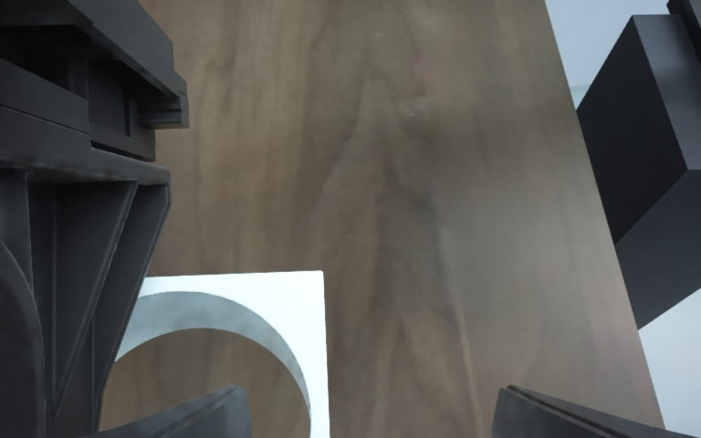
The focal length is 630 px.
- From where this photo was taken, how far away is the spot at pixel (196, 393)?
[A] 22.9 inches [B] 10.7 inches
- B
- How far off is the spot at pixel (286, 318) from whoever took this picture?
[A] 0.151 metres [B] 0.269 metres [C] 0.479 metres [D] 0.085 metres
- A
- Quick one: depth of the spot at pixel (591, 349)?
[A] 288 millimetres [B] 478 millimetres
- A
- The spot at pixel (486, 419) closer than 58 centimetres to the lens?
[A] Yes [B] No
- A
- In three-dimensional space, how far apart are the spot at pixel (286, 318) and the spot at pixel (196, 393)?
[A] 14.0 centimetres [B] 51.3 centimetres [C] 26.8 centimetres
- A
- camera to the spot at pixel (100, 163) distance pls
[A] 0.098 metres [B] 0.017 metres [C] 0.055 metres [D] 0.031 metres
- A
